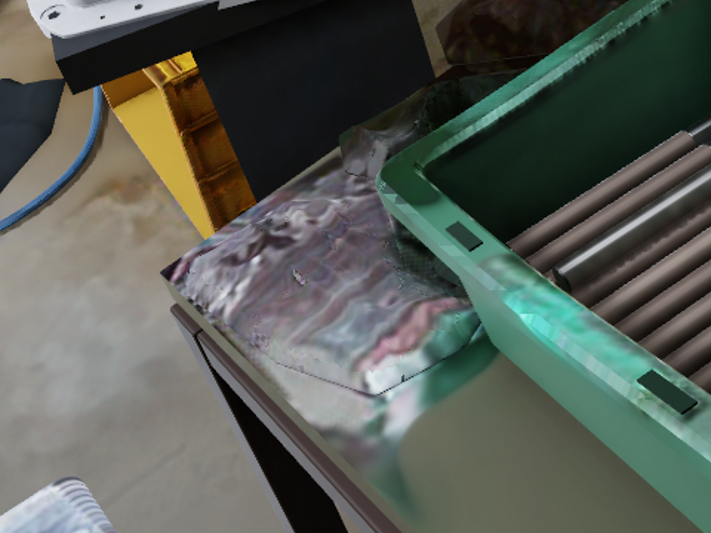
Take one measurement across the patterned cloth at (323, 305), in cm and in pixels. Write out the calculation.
Actual size ≈ 8.3 cm
Edge pixels: (265, 354), (396, 246)
Size in pixels = sqrt((396 - 265)^2 + (354 - 246)^2) = 170 px
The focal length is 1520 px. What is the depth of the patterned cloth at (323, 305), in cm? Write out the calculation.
Distance = focal length * actual size / size in pixels = 1520 * 8.3 / 170 = 74.2 cm
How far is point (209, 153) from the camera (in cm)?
169.8
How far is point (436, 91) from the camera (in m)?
0.779
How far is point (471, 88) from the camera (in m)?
0.782
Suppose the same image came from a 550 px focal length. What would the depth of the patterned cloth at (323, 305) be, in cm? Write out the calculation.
Distance = focal length * actual size / size in pixels = 550 * 8.3 / 170 = 26.9 cm
